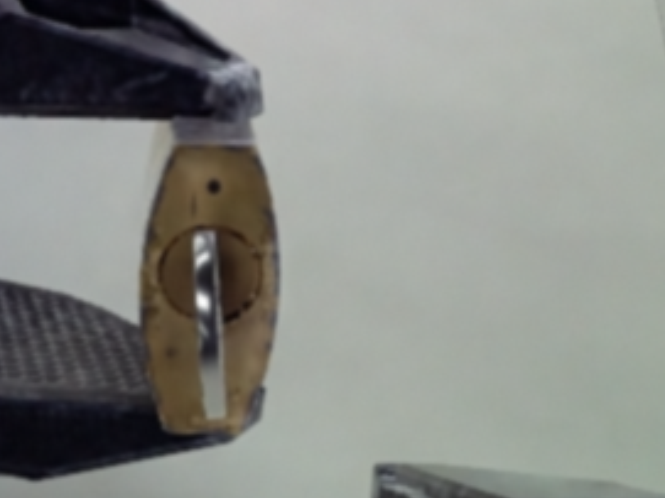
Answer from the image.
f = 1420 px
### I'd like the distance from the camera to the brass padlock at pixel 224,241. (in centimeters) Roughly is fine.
11 centimeters

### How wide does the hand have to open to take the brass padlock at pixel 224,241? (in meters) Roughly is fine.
0.01 meters

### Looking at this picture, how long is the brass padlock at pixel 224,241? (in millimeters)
26 millimeters

